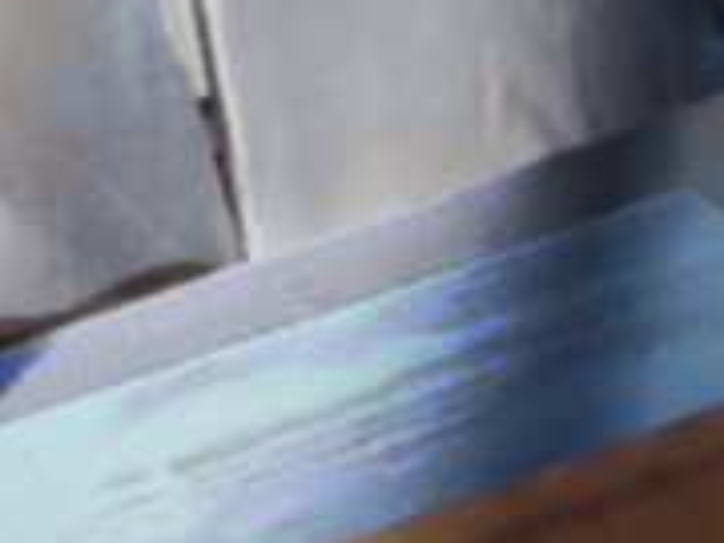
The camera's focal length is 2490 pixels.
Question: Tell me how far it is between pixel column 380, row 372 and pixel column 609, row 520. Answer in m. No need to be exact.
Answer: 0.07 m

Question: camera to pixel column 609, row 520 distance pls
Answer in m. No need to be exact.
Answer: 0.34 m

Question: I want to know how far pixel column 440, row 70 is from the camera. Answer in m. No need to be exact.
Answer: 0.63 m

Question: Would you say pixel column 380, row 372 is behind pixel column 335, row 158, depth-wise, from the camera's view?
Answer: no

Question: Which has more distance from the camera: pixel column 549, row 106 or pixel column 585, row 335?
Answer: pixel column 549, row 106

